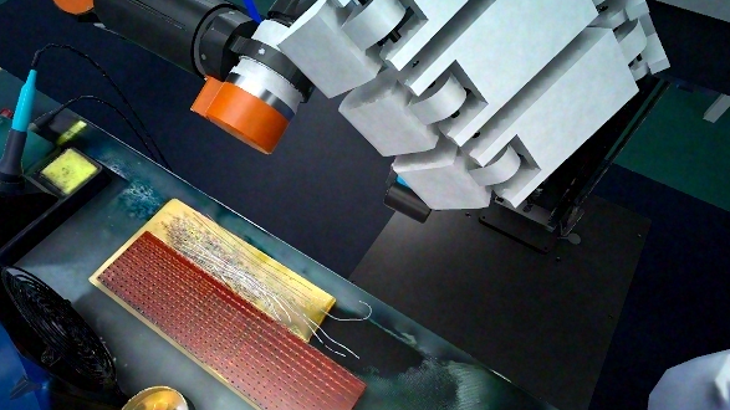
What's the distance to the point at (243, 209) from the camera position in millimetres? Digits only. Answer: 1473
What's the distance to the round metallic container at (137, 408) from the camera position in millimetres? Digits only. Answer: 437
What's the distance to the point at (409, 155) from the camera position in millimetres? Digits only. Answer: 167
What's the distance to the point at (198, 31) from the camera position in millimetres? Digits only. Answer: 398
What's the distance to the red perforated board at (311, 379) from the camera position in millimetres? Digits only. Answer: 444
What's the distance to the yellow sponge at (66, 167) from the camera position in millimetres? Digits only. Answer: 579
